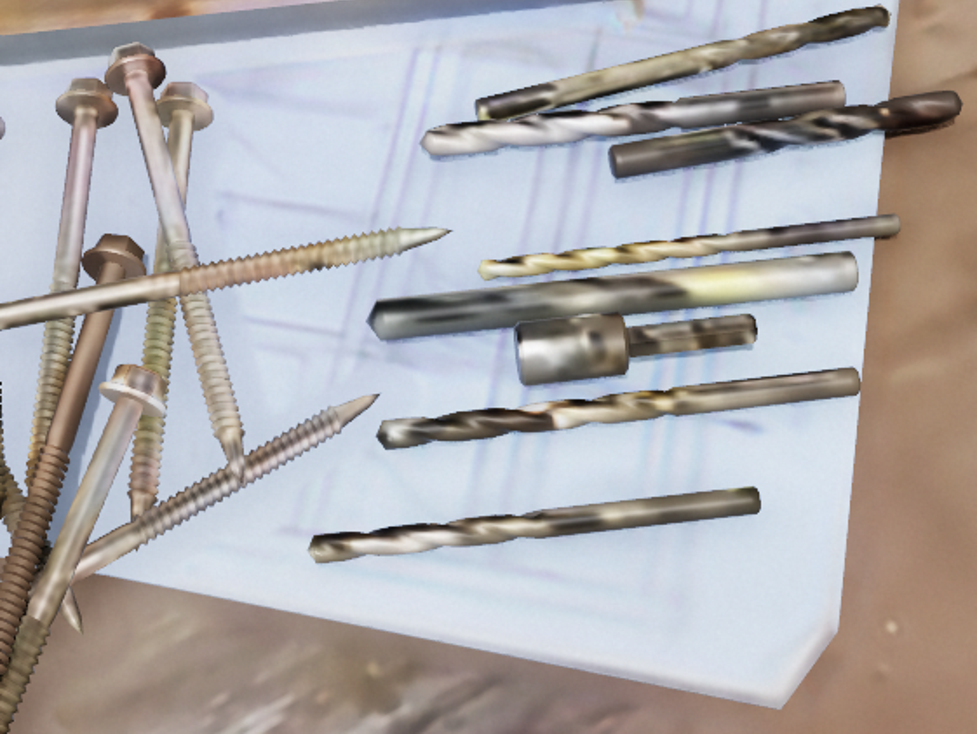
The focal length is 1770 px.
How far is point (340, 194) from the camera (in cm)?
36.7
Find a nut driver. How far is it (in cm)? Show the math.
Location: (580, 354)
Edges: (515, 354), (757, 328)
Size in the image = √((757 - 515)² + (354 - 328)²) = 243 px
True size ≈ 4.8 cm
Depth = focal length × true size / size in the image = 1770 × 4.8 / 243 = 35.0 cm
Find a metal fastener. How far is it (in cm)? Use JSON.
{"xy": [26, 546], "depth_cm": 31.0}
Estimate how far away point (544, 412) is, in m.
0.337
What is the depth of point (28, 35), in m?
0.384
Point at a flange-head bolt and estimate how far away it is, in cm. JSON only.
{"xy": [141, 63], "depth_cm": 36.2}
